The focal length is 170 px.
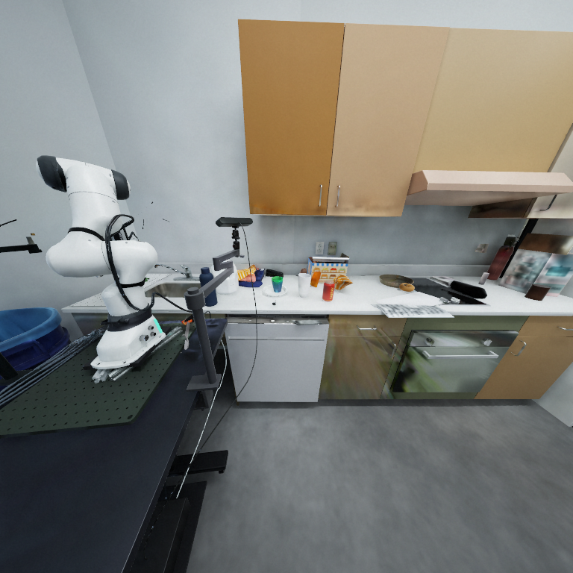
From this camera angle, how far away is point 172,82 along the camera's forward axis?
1.028 m

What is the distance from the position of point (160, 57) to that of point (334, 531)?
2704mm

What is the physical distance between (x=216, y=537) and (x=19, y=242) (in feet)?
6.423

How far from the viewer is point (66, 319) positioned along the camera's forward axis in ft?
4.067

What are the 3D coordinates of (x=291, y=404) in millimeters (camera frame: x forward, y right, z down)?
(1301, 38, 928)

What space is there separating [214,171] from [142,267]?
0.994m

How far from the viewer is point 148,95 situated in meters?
1.049

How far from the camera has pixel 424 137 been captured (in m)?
0.874

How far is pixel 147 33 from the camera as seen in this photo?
95.0 centimetres

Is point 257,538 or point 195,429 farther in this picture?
point 195,429

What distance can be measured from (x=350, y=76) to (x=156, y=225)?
5.083ft

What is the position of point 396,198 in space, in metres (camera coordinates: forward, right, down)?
(0.975, 0.647, -0.516)

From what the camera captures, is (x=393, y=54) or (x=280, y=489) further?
(x=280, y=489)

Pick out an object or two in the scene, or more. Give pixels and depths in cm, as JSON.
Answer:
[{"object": "drawer", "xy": [353, 324], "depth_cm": 98.8}, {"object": "oven door", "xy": [405, 373], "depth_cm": 111.4}, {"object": "cupboard door", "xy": [348, 366], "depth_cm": 111.7}, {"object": "printed sheet", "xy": [415, 310], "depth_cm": 94.2}]

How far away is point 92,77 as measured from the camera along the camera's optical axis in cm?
101.7

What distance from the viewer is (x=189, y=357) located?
25.79 inches

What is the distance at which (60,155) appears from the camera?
103.1cm

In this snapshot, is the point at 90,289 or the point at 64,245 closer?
the point at 64,245
